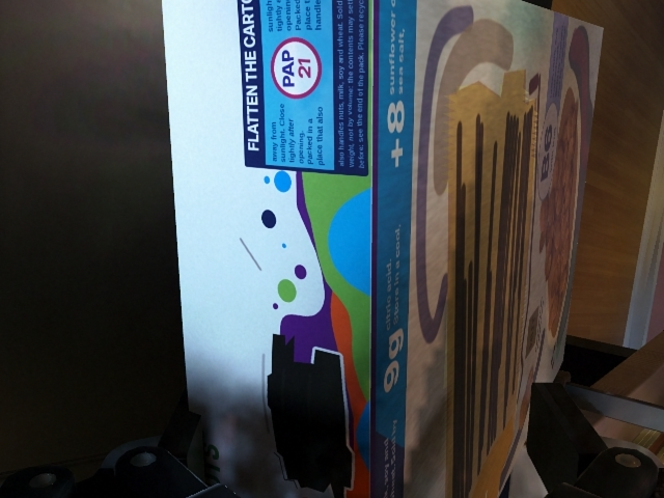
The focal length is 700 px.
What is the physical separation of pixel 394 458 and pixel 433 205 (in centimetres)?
5.9

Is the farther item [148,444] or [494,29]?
[494,29]

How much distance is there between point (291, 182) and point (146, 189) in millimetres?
101

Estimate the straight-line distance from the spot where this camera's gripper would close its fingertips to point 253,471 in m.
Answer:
0.05

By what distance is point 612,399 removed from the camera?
1.662ft

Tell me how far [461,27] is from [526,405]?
20.4cm

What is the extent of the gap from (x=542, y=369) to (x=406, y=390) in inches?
8.02

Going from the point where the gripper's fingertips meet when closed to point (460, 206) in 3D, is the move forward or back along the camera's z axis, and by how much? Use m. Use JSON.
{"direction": "back", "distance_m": 0.021}

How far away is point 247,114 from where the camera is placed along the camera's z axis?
13.9 centimetres

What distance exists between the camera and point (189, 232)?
6.15 inches

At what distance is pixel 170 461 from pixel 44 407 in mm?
83

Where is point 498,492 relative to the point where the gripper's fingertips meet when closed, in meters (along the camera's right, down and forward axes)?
(0.057, 0.058, 0.083)

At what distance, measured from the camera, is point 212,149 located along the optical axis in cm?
14.6

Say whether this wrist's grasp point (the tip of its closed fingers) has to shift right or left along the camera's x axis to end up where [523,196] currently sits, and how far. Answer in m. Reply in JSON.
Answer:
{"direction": "right", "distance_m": 0.056}

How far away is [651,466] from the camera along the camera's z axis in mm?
142

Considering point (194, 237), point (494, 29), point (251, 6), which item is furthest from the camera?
point (494, 29)

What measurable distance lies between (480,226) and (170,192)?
0.10 metres

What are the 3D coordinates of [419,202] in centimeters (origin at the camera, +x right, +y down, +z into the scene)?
(1.9, -1.0, 15.5)

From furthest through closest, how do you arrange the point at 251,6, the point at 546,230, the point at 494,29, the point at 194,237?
the point at 546,230 → the point at 494,29 → the point at 194,237 → the point at 251,6

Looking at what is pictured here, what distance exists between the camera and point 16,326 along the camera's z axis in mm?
197

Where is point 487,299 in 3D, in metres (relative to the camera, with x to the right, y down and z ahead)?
(0.049, 0.016, 0.220)

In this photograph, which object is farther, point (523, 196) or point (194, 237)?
point (523, 196)

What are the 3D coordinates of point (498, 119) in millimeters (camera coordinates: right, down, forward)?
(48, -38, 204)

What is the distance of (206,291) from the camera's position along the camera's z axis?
15.8 cm

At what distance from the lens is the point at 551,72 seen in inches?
10.23

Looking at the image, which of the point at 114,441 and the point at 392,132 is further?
the point at 114,441

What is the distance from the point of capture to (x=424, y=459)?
18.2cm
